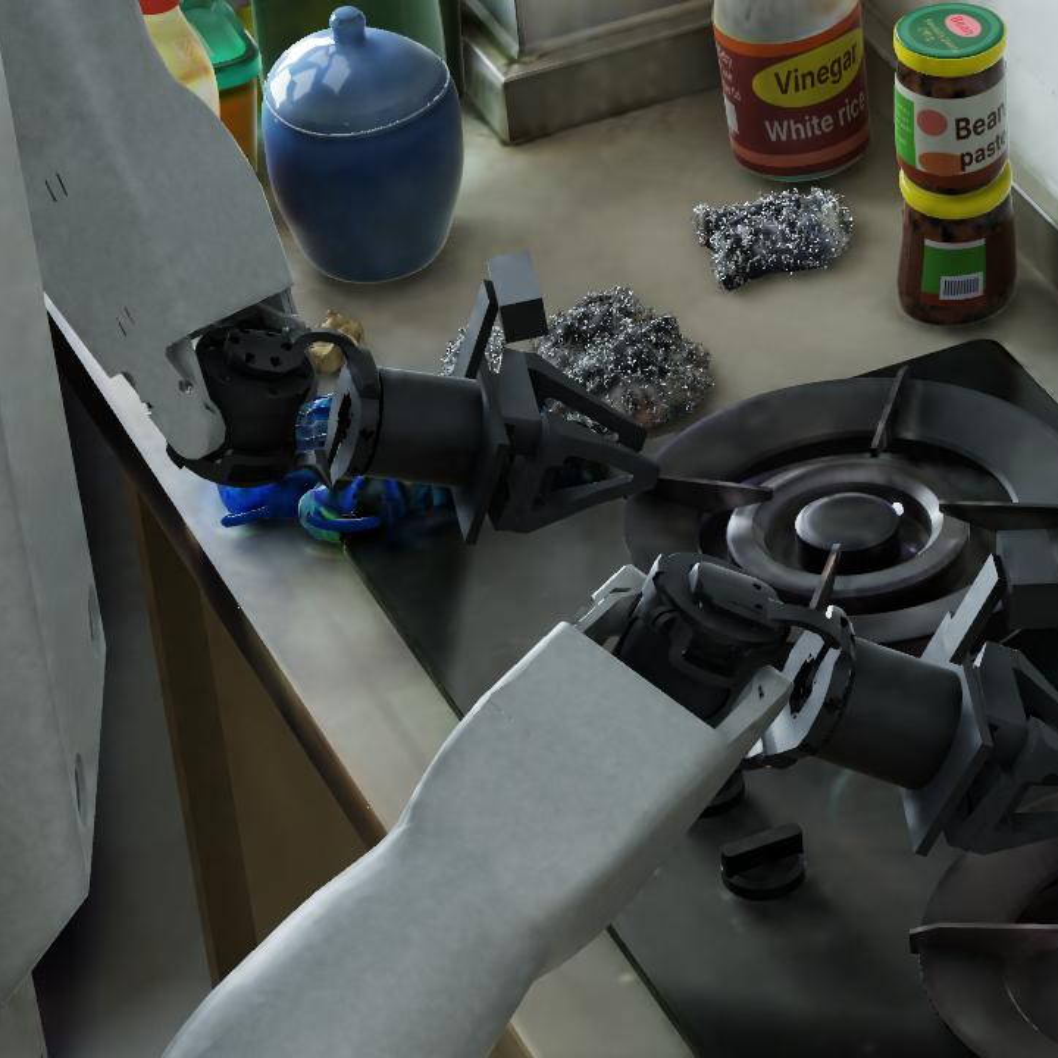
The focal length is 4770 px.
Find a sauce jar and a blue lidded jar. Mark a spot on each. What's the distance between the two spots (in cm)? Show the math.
Sauce jar: pixel (954, 194), depth ≈ 274.9 cm
Blue lidded jar: pixel (407, 202), depth ≈ 282.2 cm
Gap in the image plane ≈ 32.2 cm
Depth gap = 282.2 - 274.9 = 7.3 cm
Distance = √(gap in the image plane² + depth gap²) = √(32.2² + 7.3²) = 33.0 cm
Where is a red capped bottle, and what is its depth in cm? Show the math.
Position in the image: (816, 46)
Edge pixels: (723, 93), (866, 81)
Apparent span = √((866 - 723)² + (93 - 81)²) = 144 px
True span ≈ 8.9 cm
Distance = focal length × true span / apparent span = 4770 × 8.9 / 144 = 294.8 cm
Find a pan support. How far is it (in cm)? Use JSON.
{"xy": [988, 904], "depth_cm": 229.7}
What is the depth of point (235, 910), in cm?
316.6
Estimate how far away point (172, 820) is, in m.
3.334
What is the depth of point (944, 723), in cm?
211.4
